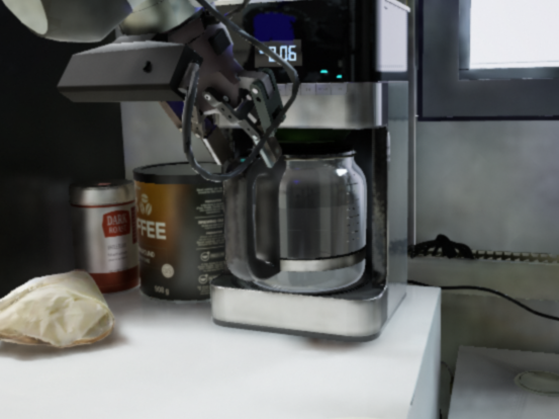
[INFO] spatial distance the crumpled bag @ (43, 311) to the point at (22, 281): 0.161 m
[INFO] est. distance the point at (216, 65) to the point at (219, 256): 0.331 m
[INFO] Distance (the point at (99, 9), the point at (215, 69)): 0.186 m
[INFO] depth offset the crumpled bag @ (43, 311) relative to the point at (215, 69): 0.119 m
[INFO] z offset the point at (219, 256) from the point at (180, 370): 0.201 m
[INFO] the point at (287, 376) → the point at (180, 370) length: 0.105 m
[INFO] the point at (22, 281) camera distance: 0.839 m
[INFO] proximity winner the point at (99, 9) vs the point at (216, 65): the point at (99, 9)
